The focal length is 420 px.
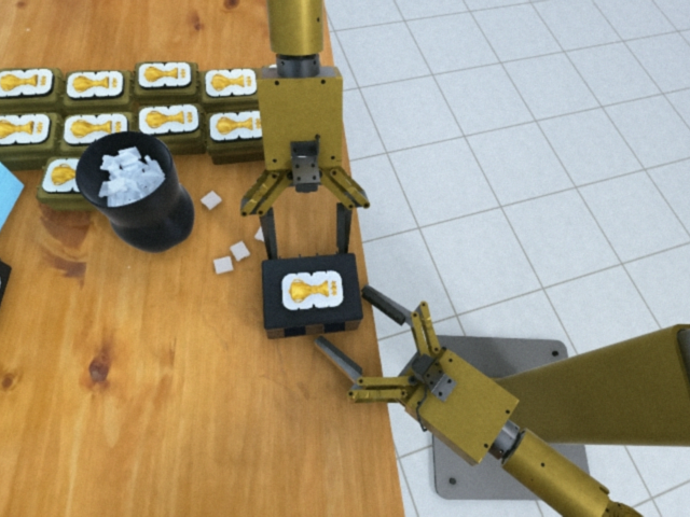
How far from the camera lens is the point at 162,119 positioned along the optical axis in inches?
23.57

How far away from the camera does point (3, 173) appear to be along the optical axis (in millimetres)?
557

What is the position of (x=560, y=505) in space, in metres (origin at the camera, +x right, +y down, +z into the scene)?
(0.212, 0.244, 0.414)

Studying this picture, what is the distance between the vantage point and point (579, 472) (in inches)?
16.60

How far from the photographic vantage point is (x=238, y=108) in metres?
0.66

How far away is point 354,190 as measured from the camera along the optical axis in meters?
0.49

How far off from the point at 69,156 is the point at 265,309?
1.163 ft

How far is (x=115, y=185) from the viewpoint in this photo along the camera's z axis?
0.50m

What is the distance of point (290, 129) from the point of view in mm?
429

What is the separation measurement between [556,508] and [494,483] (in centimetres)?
84.2

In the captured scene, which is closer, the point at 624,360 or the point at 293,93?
the point at 293,93

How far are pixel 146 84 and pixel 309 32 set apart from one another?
0.37m

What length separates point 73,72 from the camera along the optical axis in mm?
631

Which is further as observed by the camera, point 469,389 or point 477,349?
point 477,349

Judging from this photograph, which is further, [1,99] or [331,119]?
[1,99]

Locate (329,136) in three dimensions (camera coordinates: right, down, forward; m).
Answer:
(-0.016, -0.127, 0.439)

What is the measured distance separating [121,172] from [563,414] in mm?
868
